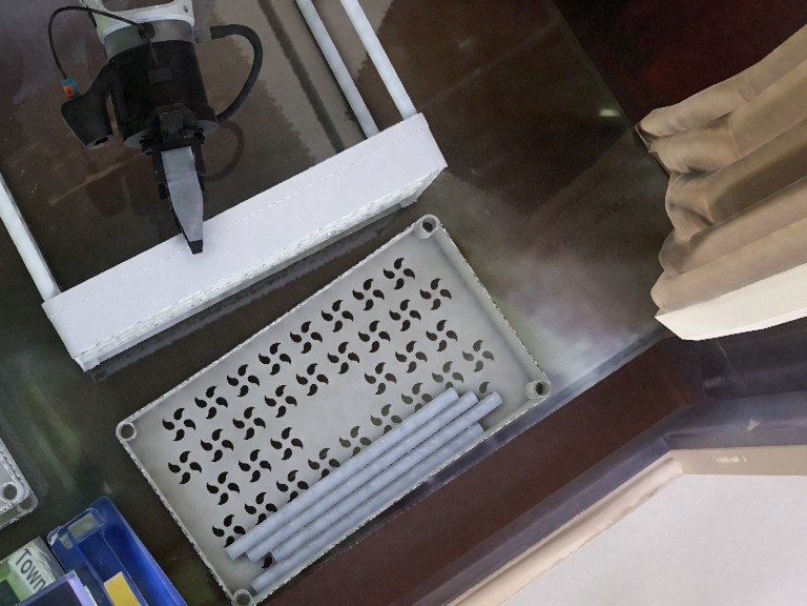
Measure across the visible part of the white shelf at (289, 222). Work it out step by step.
Real size ≈ 34.6 cm
Opposite edges: (61, 338), (438, 148)
Size in the image = √((438 - 61)² + (338 - 148)²) = 422 px
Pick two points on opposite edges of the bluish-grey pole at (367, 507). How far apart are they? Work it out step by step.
Real size ≈ 25.6 cm
Opposite edges: (254, 588), (481, 426)
Size in the image = √((481 - 254)² + (588 - 426)²) = 279 px
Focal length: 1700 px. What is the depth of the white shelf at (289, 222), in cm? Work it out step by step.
Distance = focal length × real size / size in the image = 1700 × 34.6 / 422 = 139.4 cm
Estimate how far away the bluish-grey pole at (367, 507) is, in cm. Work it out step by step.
Distance = focal length × real size / size in the image = 1700 × 25.6 / 279 = 156.0 cm
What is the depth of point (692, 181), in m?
1.323
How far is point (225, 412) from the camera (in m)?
1.565
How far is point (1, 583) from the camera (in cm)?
141.3
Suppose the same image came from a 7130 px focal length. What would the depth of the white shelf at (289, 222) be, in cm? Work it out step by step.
Distance = focal length × real size / size in the image = 7130 × 34.6 / 422 = 584.6 cm
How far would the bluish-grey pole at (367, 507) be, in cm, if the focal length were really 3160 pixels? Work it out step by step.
Distance = focal length × real size / size in the image = 3160 × 25.6 / 279 = 289.9 cm
